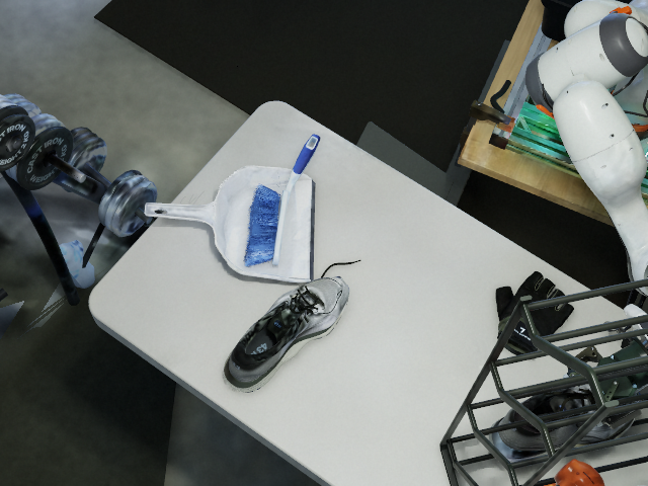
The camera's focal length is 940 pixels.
- What is the true length of the grey shoe at pixel 277,333, not its size in pixels?
- 0.29 metres
- I need to know which is nearer the camera, the black rack at pixel 529,417 or the grey shoe at pixel 277,333.
- the black rack
